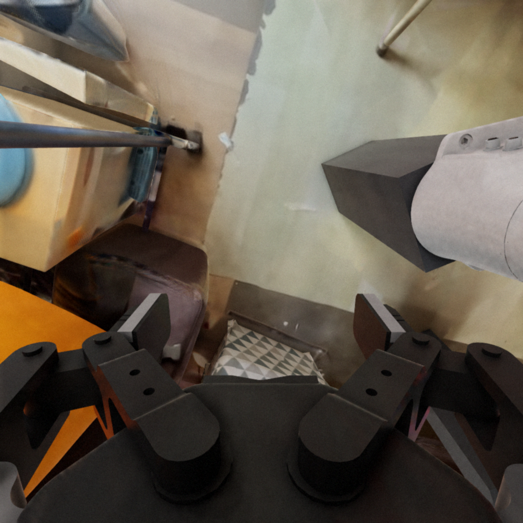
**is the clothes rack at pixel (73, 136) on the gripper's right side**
No.

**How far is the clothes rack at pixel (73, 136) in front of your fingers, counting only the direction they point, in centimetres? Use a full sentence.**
Along the gripper's pointing direction, the clothes rack at pixel (73, 136) lies ahead of the fingertips by 21.6 cm.

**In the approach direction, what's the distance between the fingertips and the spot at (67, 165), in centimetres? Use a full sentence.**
Only counting the approach direction, the spot at (67, 165) is forward of the fingertip plane by 29.8 cm.

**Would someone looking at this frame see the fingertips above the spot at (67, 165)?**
No.

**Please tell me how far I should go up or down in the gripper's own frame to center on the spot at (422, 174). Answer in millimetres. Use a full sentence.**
In the tool frame, the vertical correction needed to align with the spot at (422, 174) is 51 mm up.

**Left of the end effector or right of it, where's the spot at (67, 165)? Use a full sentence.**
To grasp the spot at (67, 165), the jaws have to slide left.

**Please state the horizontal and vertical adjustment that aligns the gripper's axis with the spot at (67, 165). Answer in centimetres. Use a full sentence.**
The alignment correction needed for the spot at (67, 165) in the gripper's frame is 25.6 cm left and 6.1 cm up.

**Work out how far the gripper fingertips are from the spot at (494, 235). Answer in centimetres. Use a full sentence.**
Distance from the claw tips to the spot at (494, 235) is estimated at 25.9 cm.

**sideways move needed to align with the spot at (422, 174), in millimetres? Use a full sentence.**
The lateral shift required before the jaws line up with the spot at (422, 174) is 199 mm right.

